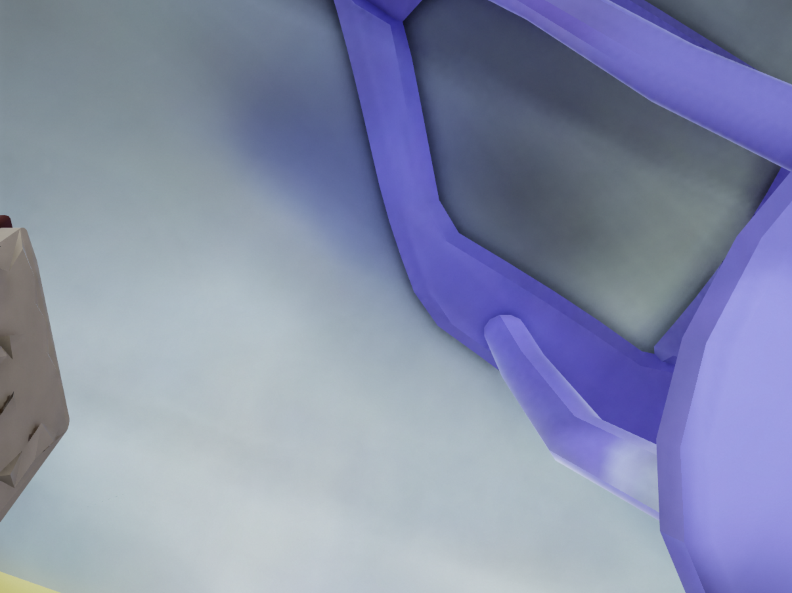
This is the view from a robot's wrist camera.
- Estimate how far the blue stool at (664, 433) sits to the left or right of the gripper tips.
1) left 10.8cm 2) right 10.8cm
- 2)
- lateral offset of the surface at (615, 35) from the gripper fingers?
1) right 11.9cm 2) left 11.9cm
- 1)
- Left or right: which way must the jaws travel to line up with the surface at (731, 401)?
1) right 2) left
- 1)
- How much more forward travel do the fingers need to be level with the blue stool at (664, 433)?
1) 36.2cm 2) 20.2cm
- 2)
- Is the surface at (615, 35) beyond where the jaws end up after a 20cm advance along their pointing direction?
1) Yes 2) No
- 1)
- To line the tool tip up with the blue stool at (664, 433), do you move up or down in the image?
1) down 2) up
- 1)
